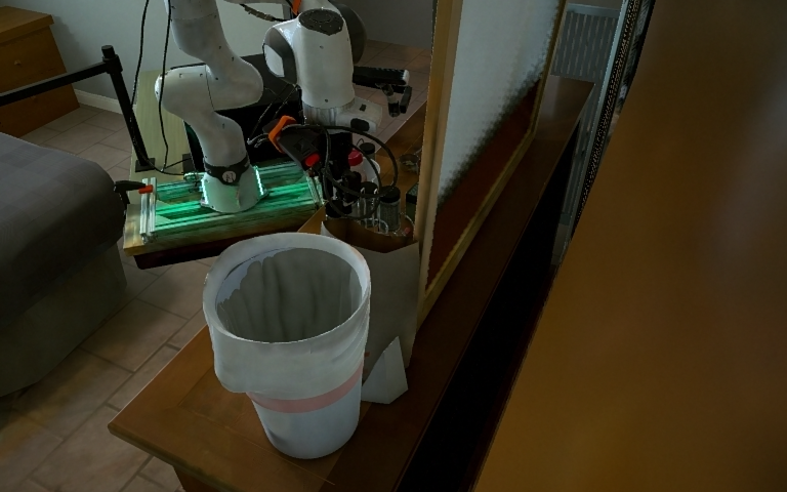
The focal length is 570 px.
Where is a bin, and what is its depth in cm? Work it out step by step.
Pixel: (266, 313)
Endpoints: (278, 449), (290, 232)
Size in the image = √((290 − 278)² + (449 − 232)²) = 217 px
Real size ≈ 35.6 cm
Distance from the camera = focal length × real size / size in the image = 570 × 35.6 / 217 = 93.5 cm
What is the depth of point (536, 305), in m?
2.454
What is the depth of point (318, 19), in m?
0.860
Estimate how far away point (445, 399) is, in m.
1.178
